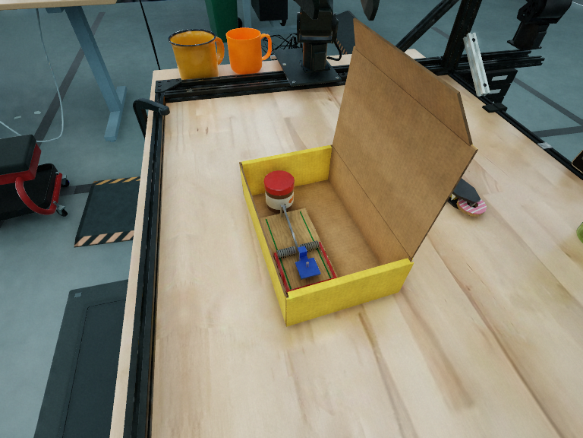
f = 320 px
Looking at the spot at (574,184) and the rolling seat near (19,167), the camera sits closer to the spot at (574,184).
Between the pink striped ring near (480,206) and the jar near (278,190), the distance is 0.321 metres.
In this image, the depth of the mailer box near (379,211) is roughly 0.418 metres.
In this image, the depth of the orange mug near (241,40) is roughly 0.770 metres.
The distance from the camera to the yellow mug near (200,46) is 0.739 metres.
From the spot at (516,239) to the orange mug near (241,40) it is 0.706 metres.
